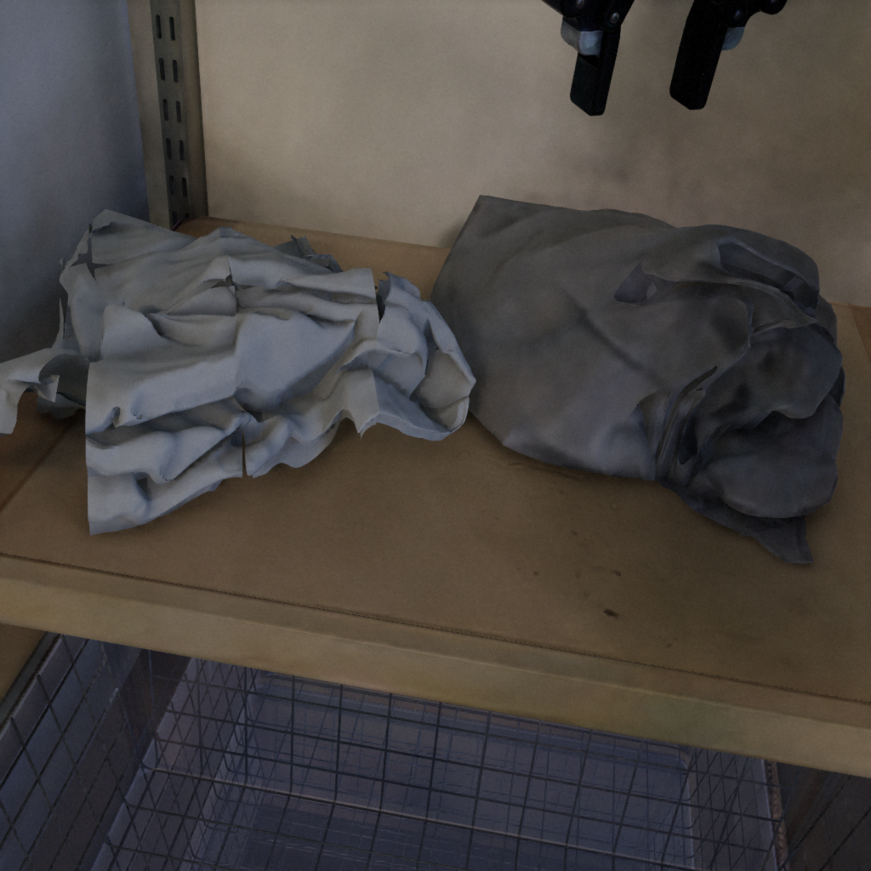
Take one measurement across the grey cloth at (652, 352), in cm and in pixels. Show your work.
Physical span: about 15.2 cm
Edges: (603, 473), (705, 224)
Span in pixels = sqrt((705 - 603)^2 + (473 - 224)^2) = 269 px
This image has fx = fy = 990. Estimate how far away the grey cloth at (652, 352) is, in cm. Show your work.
Depth = focal length * physical span / span in pixels = 990 * 15.2 / 269 = 55.9 cm
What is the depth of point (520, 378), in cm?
60.5
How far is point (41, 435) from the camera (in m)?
0.58
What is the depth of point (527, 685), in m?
0.47
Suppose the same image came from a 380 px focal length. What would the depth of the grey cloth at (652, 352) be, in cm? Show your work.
Depth = focal length * physical span / span in pixels = 380 * 15.2 / 269 = 21.5 cm
